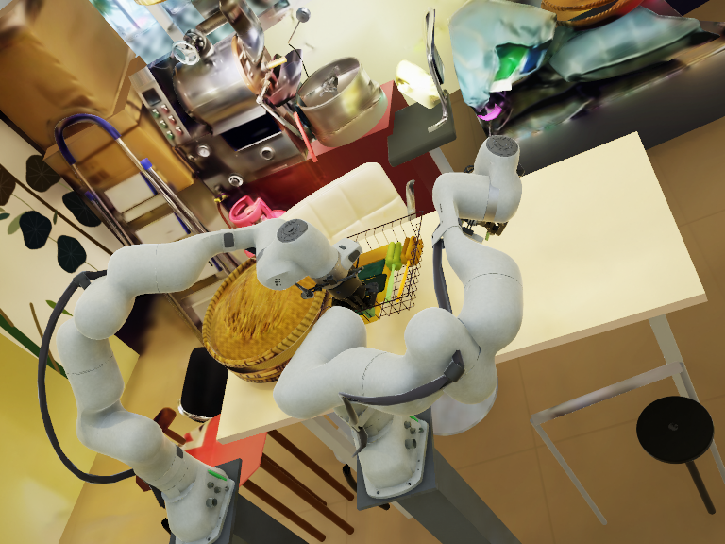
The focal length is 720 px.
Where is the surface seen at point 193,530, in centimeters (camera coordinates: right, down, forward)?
(-42.2, 64.2, 179.3)

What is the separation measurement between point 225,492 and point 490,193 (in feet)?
3.402

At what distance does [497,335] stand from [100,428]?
3.177 feet

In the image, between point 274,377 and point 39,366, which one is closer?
point 39,366

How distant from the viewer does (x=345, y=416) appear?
157.6 cm

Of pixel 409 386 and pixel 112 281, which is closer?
pixel 409 386

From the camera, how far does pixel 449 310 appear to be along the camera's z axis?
132.7 cm

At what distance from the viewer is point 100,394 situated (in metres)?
1.623

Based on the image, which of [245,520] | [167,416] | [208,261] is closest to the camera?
[208,261]

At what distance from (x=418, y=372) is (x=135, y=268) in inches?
26.41

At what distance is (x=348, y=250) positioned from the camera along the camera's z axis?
5.394 ft

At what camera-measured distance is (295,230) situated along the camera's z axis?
5.073 feet

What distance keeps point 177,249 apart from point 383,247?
2.101 ft

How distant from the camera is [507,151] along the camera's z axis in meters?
1.489

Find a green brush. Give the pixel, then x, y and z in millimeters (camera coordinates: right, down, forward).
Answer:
[395,251], at (89, -55, 1958)

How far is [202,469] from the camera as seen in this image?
184.4 cm

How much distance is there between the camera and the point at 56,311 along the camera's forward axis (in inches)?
64.26

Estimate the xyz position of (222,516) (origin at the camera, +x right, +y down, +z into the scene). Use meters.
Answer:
(-0.356, 0.619, 1.827)
